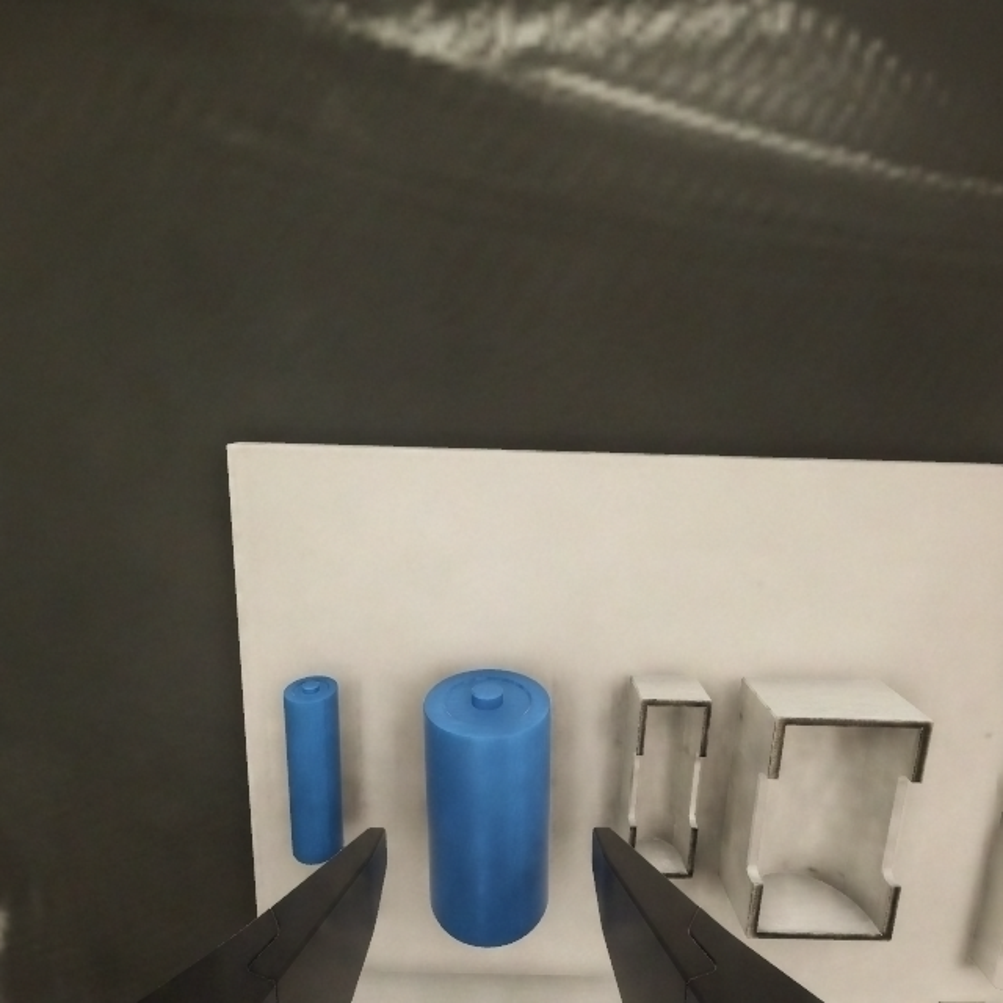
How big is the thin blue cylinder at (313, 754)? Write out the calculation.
Actual span ≈ 5.2 cm
Opposite edges: (309, 677), (320, 863)
Apparent span = √((320 - 309)² + (863 - 677)²) = 186 px
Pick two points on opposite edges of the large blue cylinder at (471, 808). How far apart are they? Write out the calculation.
Actual span ≈ 3.1 cm
Opposite edges: (426, 808), (550, 808)
Apparent span = 550 - 426 = 124 px
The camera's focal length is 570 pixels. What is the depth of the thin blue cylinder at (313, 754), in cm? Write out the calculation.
Depth = focal length · actual span / apparent span = 570 · 5.2 / 186 = 15.9 cm
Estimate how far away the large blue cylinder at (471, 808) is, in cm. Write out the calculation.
Depth = focal length · actual span / apparent span = 570 · 3.1 / 124 = 14.2 cm
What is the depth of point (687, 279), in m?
0.146
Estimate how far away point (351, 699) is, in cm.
16.2
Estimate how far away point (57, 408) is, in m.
0.152
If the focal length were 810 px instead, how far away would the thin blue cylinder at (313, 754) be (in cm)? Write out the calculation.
Depth = focal length · actual span / apparent span = 810 · 5.2 / 186 = 22.6 cm
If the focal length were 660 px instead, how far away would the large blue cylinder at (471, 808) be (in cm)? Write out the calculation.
Depth = focal length · actual span / apparent span = 660 · 3.1 / 124 = 16.5 cm
